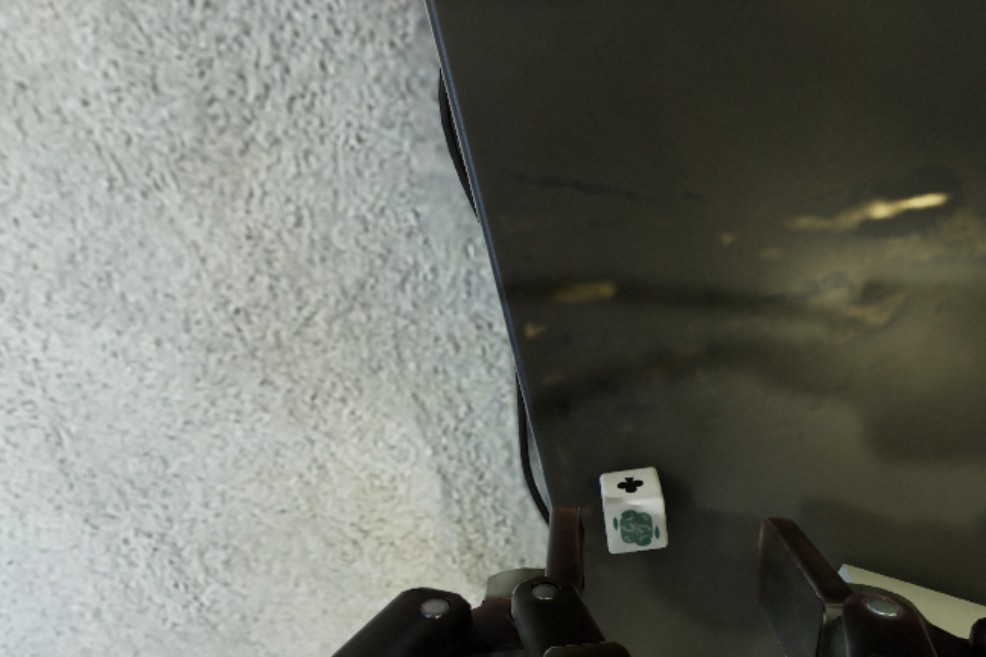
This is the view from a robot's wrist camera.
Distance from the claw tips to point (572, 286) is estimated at 6.8 centimetres.
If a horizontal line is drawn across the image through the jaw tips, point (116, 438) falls above it.
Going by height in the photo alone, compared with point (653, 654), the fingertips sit higher.
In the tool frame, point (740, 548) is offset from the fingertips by 2.7 centimetres right, 1.6 centimetres down and 3.2 centimetres forward.
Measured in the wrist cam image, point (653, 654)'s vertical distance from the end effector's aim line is 5.7 centimetres down.
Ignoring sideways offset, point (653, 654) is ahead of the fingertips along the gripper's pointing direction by 4.3 centimetres.
